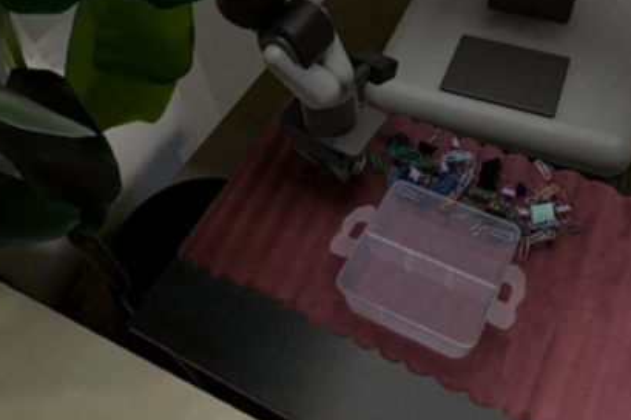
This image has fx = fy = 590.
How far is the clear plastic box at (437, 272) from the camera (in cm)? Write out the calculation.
Actual size: about 19.6 cm
Opposite edges: (336, 232), (521, 306)
Size in the image = sqrt((521 - 336)^2 + (306 - 232)^2) = 199 px
Distance from the camera = focal length * actual size / size in the image = 590 * 19.6 / 199 = 58.1 cm
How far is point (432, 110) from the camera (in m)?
1.017
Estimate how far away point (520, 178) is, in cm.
69.8
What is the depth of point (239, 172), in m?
0.716
